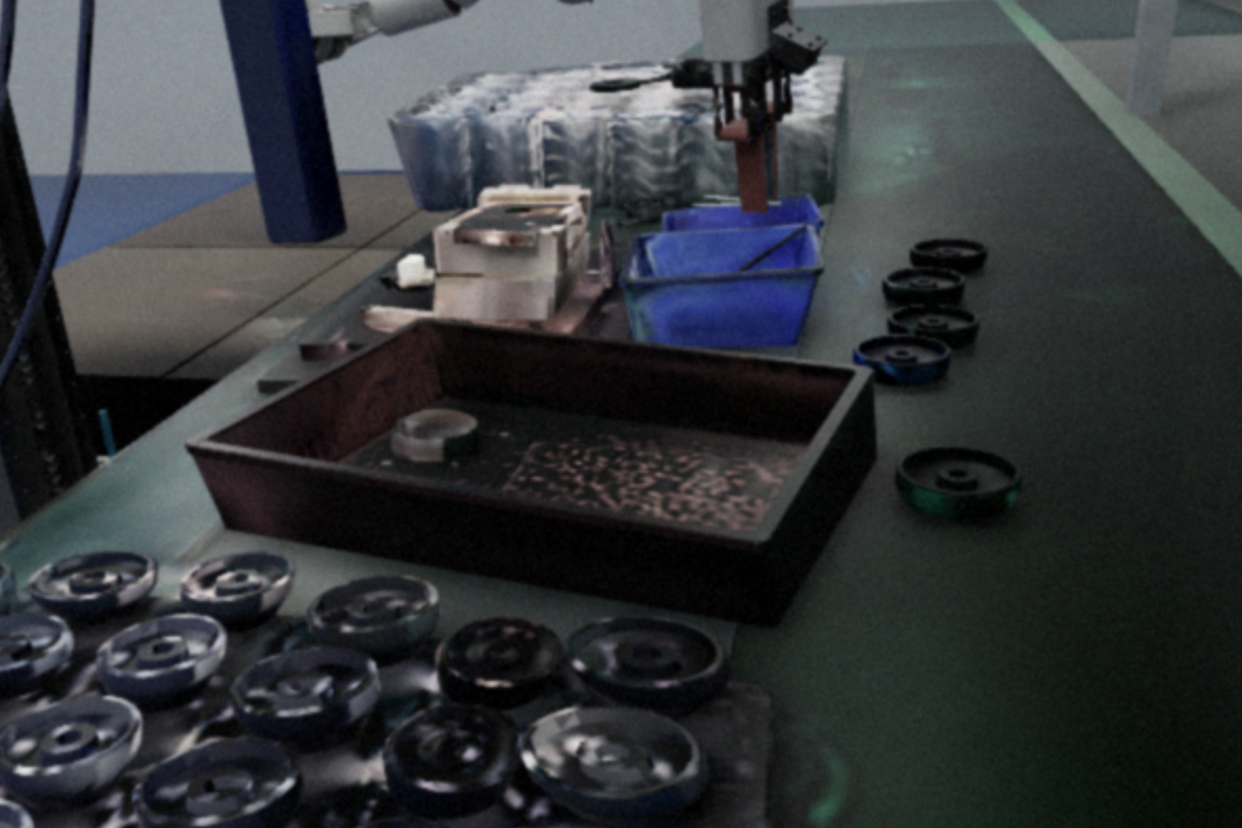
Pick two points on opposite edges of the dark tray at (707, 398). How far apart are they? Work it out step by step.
Real span ~ 34.9 cm
Opposite edges: (208, 429), (852, 501)
Span in the image = sqrt((852 - 208)**2 + (501 - 429)**2) = 648 px
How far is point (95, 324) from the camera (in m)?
2.138
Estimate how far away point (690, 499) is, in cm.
65.4
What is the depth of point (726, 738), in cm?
46.4
